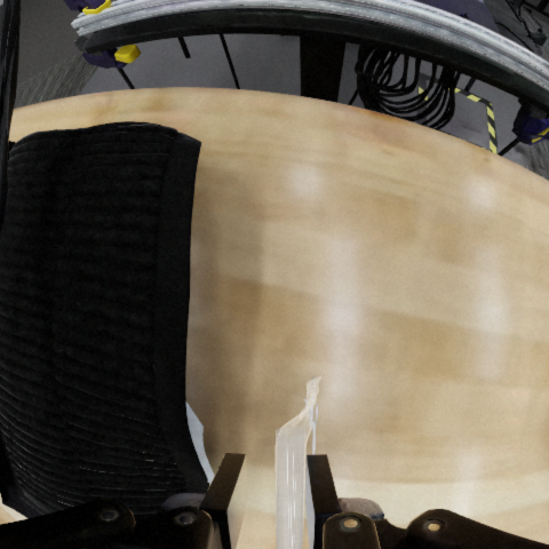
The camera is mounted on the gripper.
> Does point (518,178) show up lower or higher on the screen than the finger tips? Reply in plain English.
Point (518,178) is higher in the photo.
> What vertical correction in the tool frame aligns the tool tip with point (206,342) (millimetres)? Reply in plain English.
That's 50mm up, gripper frame.
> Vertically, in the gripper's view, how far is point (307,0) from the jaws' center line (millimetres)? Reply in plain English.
Should be 340mm up.
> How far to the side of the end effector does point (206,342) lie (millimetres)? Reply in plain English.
Approximately 29mm to the left.
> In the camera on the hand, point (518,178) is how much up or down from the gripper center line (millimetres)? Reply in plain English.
134mm up in the tool frame.
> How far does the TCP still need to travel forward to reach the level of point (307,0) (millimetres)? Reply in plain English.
52mm more.
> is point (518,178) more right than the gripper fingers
yes
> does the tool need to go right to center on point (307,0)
yes
